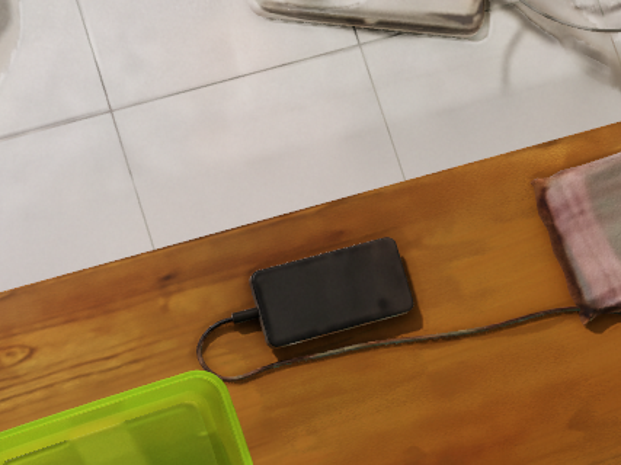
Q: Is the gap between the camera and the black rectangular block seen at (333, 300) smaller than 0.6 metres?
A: No.
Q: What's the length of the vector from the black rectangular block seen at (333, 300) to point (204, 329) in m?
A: 0.13 metres.
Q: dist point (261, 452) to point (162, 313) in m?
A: 0.17 metres.
